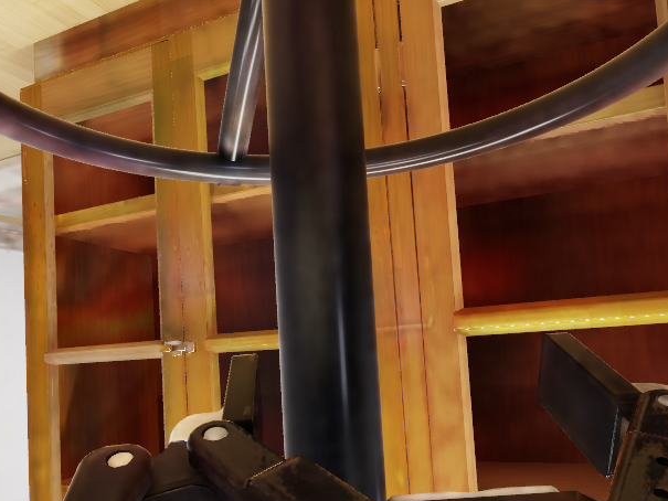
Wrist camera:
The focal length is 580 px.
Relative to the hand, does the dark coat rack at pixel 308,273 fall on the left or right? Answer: left
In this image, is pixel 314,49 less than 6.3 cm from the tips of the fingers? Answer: no
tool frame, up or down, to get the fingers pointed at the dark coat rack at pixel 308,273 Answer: up
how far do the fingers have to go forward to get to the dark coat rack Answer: ~4.3 cm
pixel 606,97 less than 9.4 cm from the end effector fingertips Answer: no
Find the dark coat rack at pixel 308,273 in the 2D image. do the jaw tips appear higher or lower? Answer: lower
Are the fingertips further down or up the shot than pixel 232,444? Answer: up
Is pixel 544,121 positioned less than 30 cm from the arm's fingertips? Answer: yes
